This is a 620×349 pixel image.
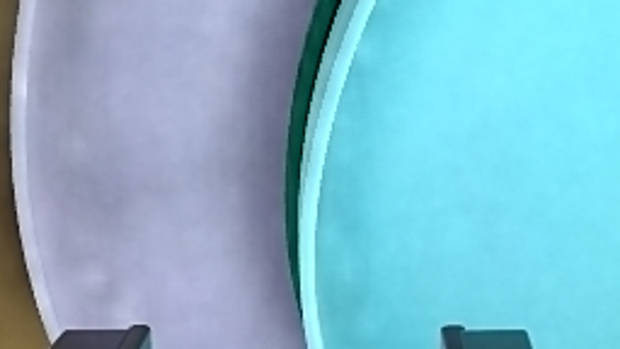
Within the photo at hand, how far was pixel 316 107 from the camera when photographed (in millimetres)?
175

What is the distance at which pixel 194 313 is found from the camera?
0.730 feet

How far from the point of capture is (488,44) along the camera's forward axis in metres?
0.198

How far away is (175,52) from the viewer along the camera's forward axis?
0.199 metres

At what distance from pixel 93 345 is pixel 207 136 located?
0.112 metres

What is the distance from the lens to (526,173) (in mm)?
213

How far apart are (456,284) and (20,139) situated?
8.0cm

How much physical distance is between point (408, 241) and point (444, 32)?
0.036 meters

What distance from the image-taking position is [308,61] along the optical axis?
18.1cm

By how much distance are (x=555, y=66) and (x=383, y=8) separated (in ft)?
0.111

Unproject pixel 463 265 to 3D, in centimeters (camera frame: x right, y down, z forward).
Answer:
(2.6, 1.5, 21.7)

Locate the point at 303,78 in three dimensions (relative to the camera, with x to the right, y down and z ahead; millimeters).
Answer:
(-1, -14, 182)

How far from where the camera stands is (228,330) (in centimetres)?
22.6

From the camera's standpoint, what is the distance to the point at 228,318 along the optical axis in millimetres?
225

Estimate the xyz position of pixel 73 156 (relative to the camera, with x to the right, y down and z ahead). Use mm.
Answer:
(-37, -3, 201)

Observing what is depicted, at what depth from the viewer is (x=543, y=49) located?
0.665 feet
